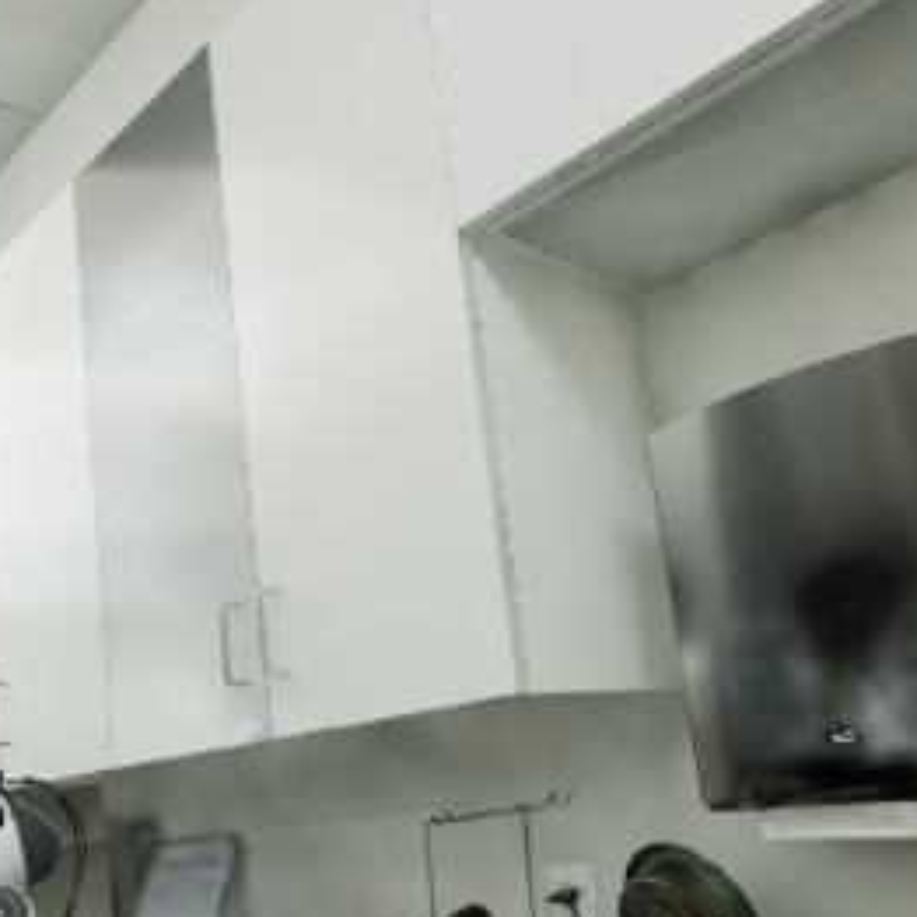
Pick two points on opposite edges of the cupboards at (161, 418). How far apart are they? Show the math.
Actual size: about 95.5 cm
Opposite edges: (134, 115), (193, 755)
Size in pixels = sqrt((193 - 134)^2 + (755 - 115)^2) = 643 px
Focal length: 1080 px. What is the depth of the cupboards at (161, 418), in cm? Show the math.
Depth = focal length * actual size / size in pixels = 1080 * 95.5 / 643 = 160.4 cm
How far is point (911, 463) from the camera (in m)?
0.883
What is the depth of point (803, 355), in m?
1.173
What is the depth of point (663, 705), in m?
1.285
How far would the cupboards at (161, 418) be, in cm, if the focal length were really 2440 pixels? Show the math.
Depth = focal length * actual size / size in pixels = 2440 * 95.5 / 643 = 362.4 cm
